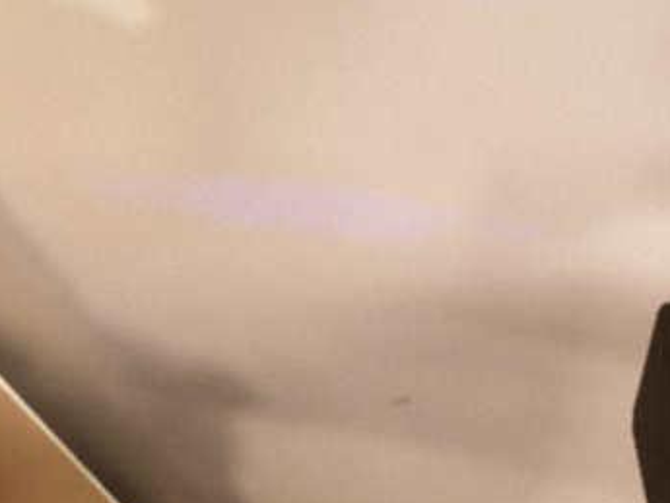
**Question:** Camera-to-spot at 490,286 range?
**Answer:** 16.9 cm

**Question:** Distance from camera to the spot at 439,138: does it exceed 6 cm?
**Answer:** Yes

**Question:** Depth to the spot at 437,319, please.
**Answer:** 17.3 cm

